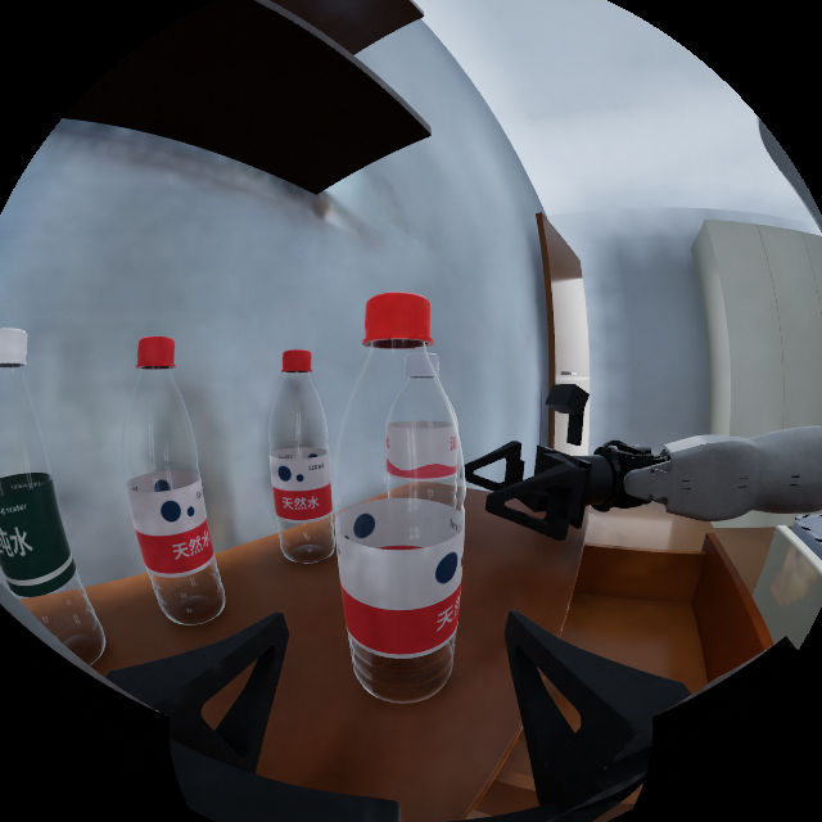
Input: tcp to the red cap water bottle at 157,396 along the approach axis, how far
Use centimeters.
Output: Approximately 7.5 cm.
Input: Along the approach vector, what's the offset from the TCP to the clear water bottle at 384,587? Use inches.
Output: About 0.7 in along the axis.
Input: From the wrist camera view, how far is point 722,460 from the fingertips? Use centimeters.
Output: I estimate 35.7 cm.
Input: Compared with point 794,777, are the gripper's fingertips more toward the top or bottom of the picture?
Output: The gripper's fingertips are closer to the top edge than point 794,777.
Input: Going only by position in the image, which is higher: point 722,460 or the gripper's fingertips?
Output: Point 722,460 is higher in the image.
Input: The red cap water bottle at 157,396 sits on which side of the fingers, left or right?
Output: Left, I think.
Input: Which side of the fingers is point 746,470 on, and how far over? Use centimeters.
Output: Around 36.6 cm to the right.
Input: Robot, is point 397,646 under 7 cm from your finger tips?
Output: Yes.
